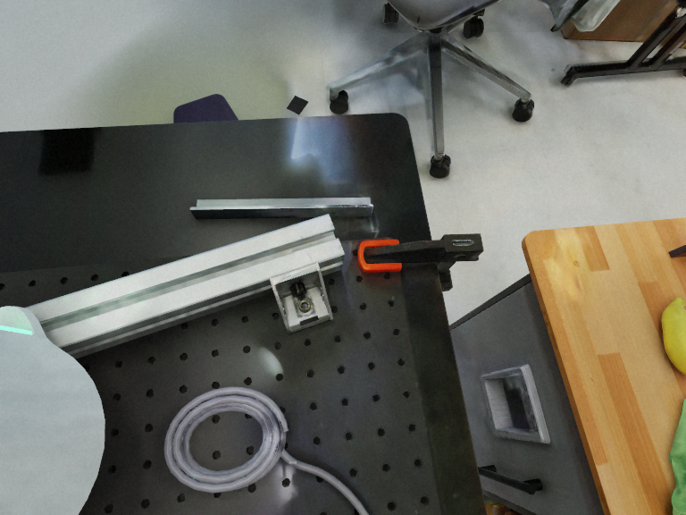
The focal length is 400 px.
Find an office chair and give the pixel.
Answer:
[433, 34]

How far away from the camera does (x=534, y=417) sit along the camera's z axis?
0.57m

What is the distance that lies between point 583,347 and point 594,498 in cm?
17.5

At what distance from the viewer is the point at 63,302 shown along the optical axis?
29.7cm

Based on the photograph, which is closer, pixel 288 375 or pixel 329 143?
pixel 288 375

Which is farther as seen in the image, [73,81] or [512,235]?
[73,81]

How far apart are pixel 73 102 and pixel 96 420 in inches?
54.30

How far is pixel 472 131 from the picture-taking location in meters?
1.33

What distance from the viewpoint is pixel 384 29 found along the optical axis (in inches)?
58.13

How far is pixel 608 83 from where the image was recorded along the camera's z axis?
1.45 metres

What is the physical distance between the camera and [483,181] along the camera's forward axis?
1260 millimetres

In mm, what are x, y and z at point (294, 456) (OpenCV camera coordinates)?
(-37, 152, 305)

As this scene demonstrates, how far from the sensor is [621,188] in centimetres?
128.2

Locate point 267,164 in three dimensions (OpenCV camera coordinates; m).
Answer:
(-0.078, -0.096, 0.409)

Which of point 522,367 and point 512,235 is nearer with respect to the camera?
point 522,367

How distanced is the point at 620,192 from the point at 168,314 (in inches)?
56.40

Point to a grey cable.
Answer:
[333, 482]

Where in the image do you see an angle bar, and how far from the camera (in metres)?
(241, 210), 0.371 metres

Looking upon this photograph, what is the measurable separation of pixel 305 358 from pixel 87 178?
28.1cm

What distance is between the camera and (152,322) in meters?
0.31
